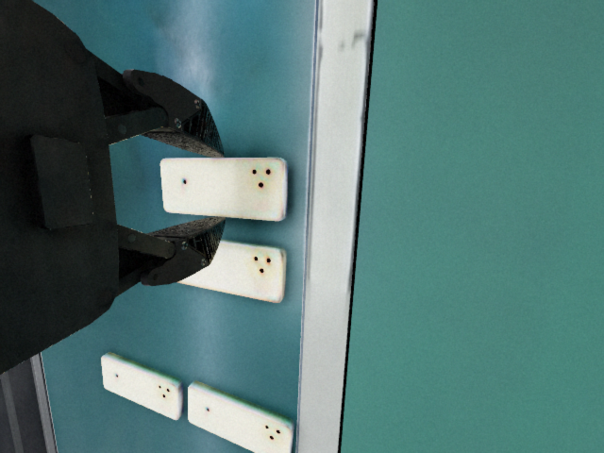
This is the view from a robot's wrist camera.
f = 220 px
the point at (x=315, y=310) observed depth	191 mm
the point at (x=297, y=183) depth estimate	180 mm
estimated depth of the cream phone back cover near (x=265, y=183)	173 mm
